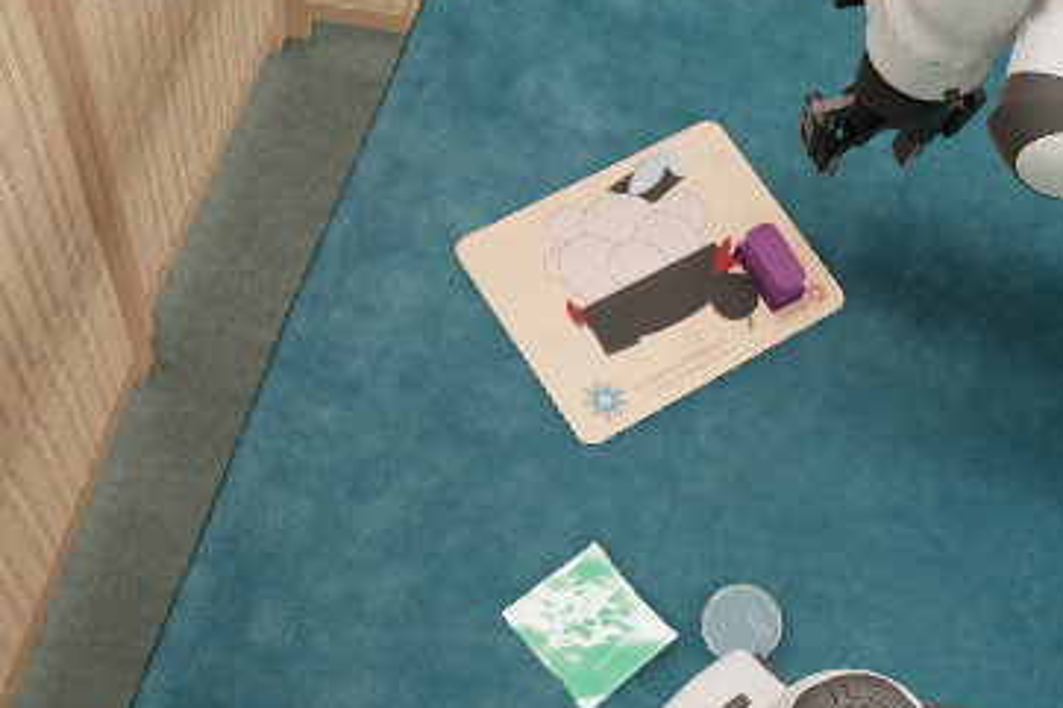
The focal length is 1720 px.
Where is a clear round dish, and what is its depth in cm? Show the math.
Pixel: (729, 627)
Endpoints: (702, 621), (780, 621)
Size in pixels = 780 - 702 = 78 px
Real size ≈ 6.0 cm
Distance = focal length × real size / size in pixels = 1720 × 6.0 / 78 = 132.3 cm
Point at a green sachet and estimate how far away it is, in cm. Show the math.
Pixel: (603, 621)
Endpoints: (549, 577), (631, 674)
Size in pixels = √((631 - 549)² + (674 - 577)²) = 127 px
Real size ≈ 9.4 cm
Distance = focal length × real size / size in pixels = 1720 × 9.4 / 127 = 127.3 cm
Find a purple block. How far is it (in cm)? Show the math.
Pixel: (773, 254)
Endpoints: (748, 232), (795, 302)
Size in pixels = √((795 - 748)² + (302 - 232)²) = 84 px
Real size ≈ 6.8 cm
Distance = focal length × real size / size in pixels = 1720 × 6.8 / 84 = 139.2 cm
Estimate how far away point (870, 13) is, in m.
1.166
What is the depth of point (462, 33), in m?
1.463
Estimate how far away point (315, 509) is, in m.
1.278
